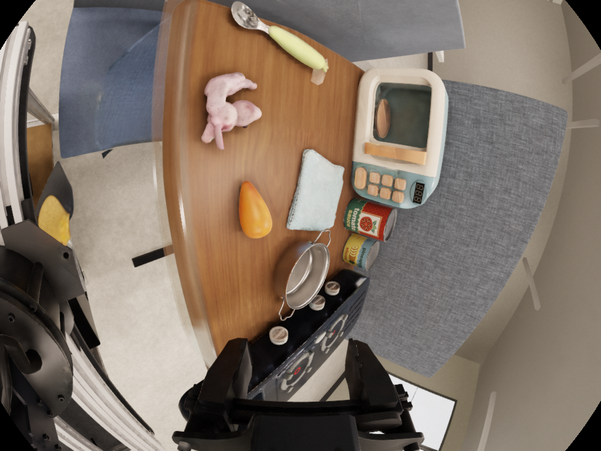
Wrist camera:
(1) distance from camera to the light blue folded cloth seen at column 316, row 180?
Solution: ~320 mm.
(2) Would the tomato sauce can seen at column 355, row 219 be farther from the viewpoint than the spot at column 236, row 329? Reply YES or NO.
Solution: YES.
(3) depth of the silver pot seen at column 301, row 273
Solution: ~374 mm.
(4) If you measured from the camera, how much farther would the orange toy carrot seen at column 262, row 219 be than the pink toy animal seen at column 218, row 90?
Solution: ~68 mm.
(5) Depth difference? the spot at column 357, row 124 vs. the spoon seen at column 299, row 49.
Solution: ~163 mm.
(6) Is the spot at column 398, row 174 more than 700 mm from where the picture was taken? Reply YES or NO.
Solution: NO.
